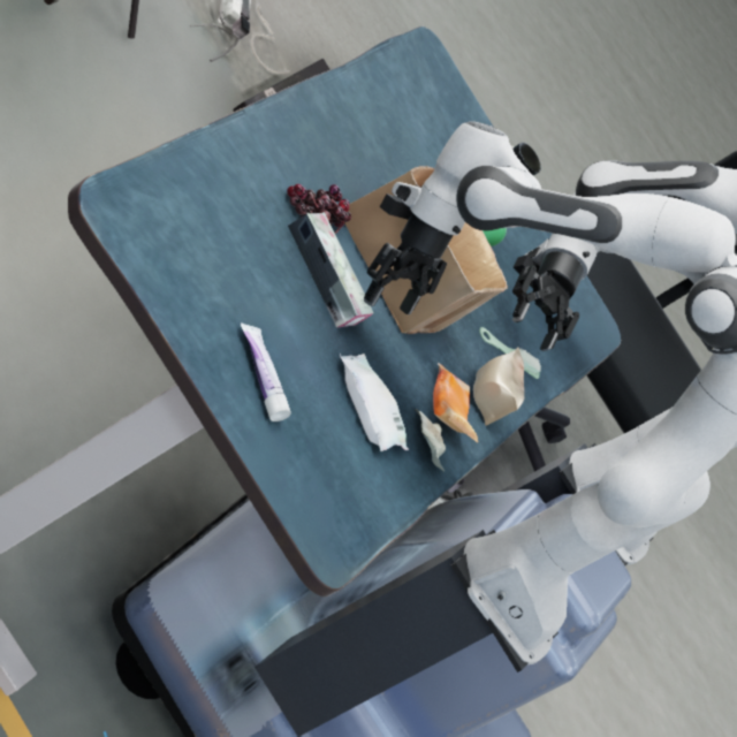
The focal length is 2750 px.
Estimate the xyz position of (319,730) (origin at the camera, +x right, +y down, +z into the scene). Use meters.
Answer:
(-0.084, 0.619, 4.700)

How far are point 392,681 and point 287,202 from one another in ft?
2.658

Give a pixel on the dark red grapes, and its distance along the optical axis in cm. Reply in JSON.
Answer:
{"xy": [336, 217], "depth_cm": 459.2}

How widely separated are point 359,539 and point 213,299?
0.432 m

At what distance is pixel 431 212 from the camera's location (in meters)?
4.348

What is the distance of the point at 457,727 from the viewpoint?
4767mm

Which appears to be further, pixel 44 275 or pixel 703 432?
pixel 44 275

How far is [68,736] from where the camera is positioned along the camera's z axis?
4.669 m

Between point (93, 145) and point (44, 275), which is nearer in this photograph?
point (44, 275)

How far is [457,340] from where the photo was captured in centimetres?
479.1

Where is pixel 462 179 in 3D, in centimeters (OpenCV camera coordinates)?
(14.5, -29.4, 426.4)

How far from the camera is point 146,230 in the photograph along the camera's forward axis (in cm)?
418.2

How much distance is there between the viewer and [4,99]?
5.437 metres

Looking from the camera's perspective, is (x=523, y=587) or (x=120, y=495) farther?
(x=120, y=495)

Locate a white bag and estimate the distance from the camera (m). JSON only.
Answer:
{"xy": [387, 419], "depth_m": 4.415}

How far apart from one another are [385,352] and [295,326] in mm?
238

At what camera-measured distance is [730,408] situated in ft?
13.792

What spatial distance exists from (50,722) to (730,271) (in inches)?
55.11

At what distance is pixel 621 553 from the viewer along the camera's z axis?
191.48 inches
